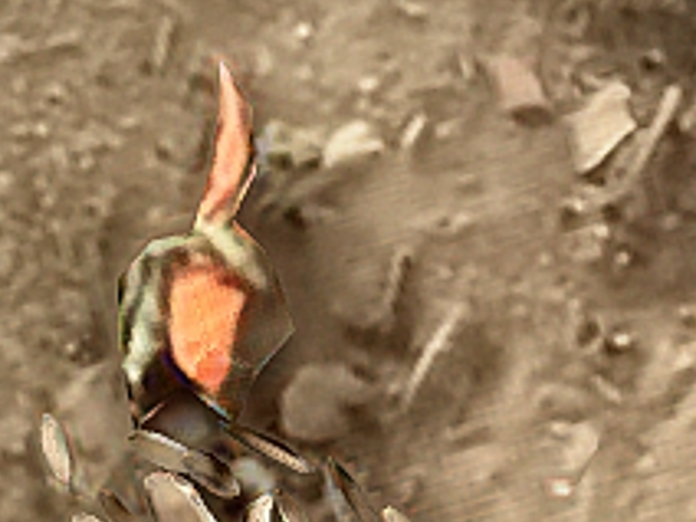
camera depth of pixel (238, 372) ... 0.169 m
depth of pixel (221, 165) ... 0.170 m
camera depth of pixel (129, 306) ... 0.165 m
distance camera to pixel (251, 247) ... 0.168 m
pixel (175, 339) distance from viewpoint ... 0.163 m
